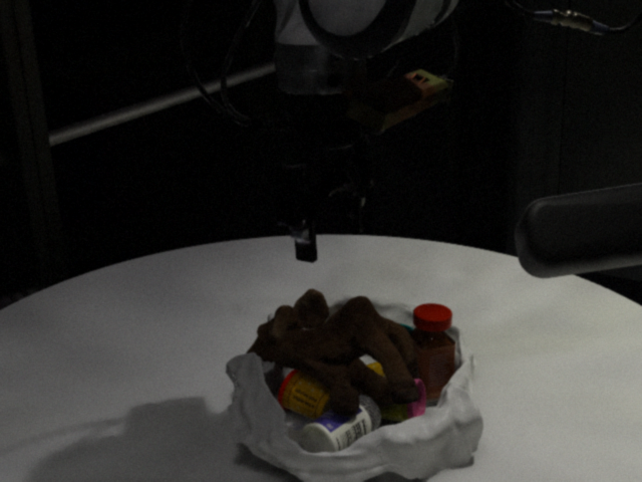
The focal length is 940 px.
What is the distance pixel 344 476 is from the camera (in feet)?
3.05

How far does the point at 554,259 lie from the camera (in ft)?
1.25

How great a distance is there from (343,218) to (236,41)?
0.770 ft

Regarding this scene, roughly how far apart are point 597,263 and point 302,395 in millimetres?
685

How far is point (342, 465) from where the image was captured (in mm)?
925

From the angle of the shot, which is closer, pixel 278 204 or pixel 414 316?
pixel 278 204

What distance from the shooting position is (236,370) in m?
1.01

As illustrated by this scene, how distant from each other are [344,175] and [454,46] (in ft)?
0.59

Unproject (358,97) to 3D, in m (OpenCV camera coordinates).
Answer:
(0.034, -0.128, 0.840)

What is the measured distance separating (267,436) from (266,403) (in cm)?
3.9

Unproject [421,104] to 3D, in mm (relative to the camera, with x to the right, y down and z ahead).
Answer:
(96, -129, 893)

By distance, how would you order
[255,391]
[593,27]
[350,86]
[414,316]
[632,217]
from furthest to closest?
[414,316] → [255,391] → [350,86] → [593,27] → [632,217]

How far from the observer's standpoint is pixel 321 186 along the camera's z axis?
926 millimetres

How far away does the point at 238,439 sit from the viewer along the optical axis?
95.7 centimetres

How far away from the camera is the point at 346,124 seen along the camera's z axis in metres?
0.91

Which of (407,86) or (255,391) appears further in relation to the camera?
(255,391)

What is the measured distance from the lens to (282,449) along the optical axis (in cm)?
93.4

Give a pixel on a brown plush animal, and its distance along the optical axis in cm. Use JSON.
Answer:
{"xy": [362, 325], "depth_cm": 99.9}
